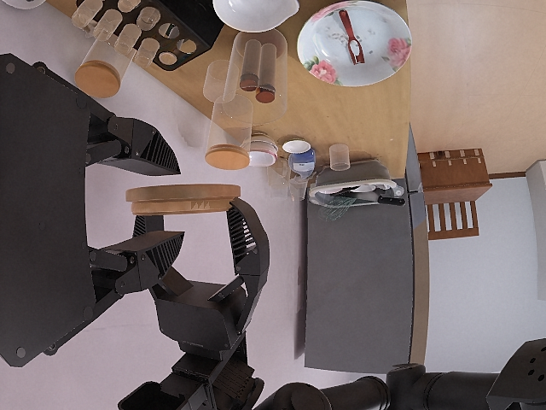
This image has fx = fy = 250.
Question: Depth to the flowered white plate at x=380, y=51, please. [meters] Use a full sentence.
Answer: The flowered white plate at x=380, y=51 has a depth from the camera of 0.373 meters.

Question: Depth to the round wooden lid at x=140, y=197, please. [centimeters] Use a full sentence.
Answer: The z-distance from the camera to the round wooden lid at x=140, y=197 is 15.8 centimeters.

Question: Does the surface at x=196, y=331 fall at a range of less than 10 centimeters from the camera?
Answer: No

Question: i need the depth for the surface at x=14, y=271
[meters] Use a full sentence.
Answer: The surface at x=14, y=271 lies at roughly 0.037 meters from the camera.

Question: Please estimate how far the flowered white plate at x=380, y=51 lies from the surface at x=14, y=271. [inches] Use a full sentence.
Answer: The flowered white plate at x=380, y=51 and the surface at x=14, y=271 are 20.6 inches apart.

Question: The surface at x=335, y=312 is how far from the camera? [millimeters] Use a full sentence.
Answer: The surface at x=335, y=312 sits 1026 millimeters from the camera.

